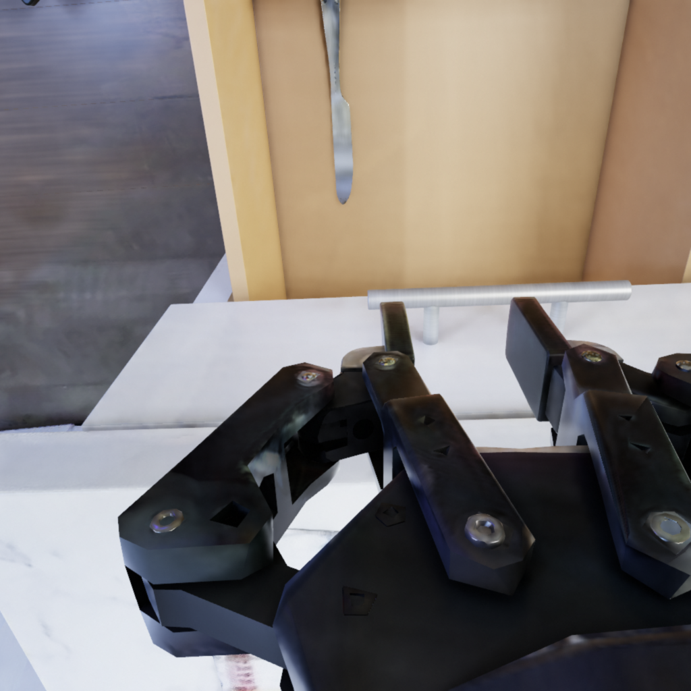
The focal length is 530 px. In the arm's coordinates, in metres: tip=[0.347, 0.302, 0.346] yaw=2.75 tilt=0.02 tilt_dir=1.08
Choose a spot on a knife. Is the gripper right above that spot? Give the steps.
Knife: pixel (338, 125)
Going straight down, the gripper lands at: (389, 134)
Offset right in the picture: about -0.053 m
Offset up in the picture: about 0.011 m
Picture right, in the arm's axes = (cos(yaw), sin(yaw)) = (cos(2.75), sin(2.75)) = (-0.924, 0.382)
Picture up, in the arm's axes = (-sin(yaw), cos(yaw)) = (-0.382, -0.924)
Move = offset right * picture right + offset up * picture up = -0.053 * (-0.924, 0.382) + 0.011 * (-0.382, -0.924) = (0.045, -0.030) m
Goal = tip + move = (0.347, 0.302) + (0.045, -0.030) = (0.392, 0.272) m
Length of the move = sqrt(0.045^2 + (-0.030)^2) = 0.054 m
Lined up (within 0.02 m)? 0.054 >= 0.02, so no
